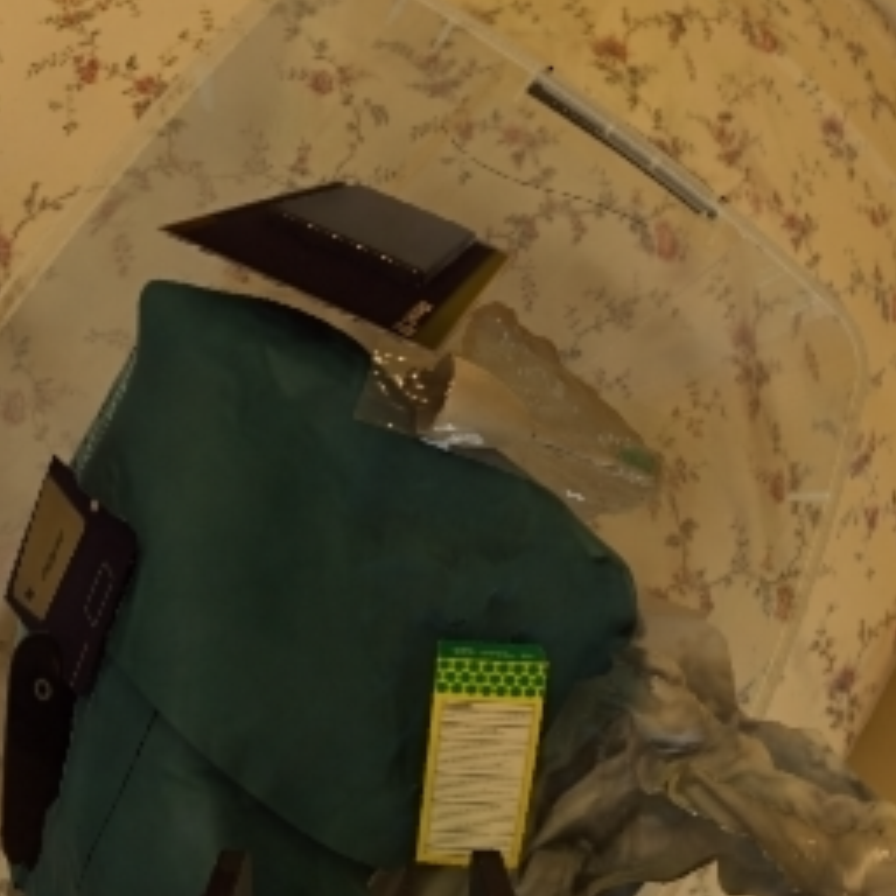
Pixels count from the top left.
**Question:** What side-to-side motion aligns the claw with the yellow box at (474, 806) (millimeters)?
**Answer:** right by 46 mm

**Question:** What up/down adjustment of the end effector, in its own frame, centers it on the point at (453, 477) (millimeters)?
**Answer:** up by 104 mm

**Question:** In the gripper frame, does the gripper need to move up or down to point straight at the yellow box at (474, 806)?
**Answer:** down

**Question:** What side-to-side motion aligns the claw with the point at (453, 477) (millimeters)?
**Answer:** right by 38 mm

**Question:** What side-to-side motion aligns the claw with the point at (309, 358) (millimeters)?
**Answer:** left by 24 mm

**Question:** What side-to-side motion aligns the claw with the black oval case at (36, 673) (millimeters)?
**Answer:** left by 154 mm

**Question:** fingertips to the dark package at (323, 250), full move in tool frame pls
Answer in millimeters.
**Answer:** left by 20 mm, then up by 208 mm, then forward by 150 mm

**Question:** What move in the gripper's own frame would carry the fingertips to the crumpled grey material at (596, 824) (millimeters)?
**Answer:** right by 110 mm, then down by 68 mm, then forward by 143 mm

